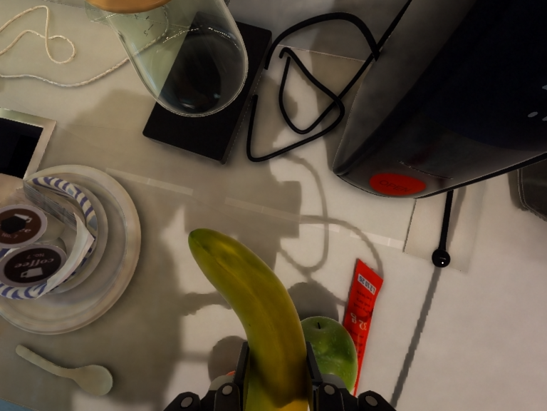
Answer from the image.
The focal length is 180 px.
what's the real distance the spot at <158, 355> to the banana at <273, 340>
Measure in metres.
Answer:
0.234 m
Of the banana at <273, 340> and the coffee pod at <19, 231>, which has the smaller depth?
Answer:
the banana
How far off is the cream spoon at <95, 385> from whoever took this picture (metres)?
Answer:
0.231 m
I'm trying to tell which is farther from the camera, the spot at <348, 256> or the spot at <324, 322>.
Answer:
the spot at <348, 256>
